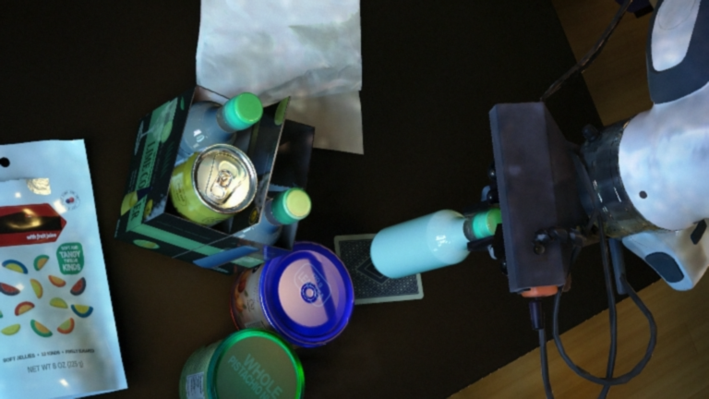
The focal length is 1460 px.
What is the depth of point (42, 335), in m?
1.13
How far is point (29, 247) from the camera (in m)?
1.16
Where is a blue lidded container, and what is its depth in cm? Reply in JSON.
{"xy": [294, 294], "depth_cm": 121.4}
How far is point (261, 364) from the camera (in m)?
1.18
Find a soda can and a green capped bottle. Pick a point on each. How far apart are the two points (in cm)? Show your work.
Soda can: at (221, 187), depth ~ 110.2 cm
Green capped bottle: at (397, 255), depth ~ 128.7 cm
Gap across the image ~ 15.0 cm
Depth gap = 128.7 - 110.2 = 18.5 cm
Total distance = sqrt(gap across the image**2 + depth gap**2) = sqrt(15.0**2 + 18.5**2) = 23.8 cm
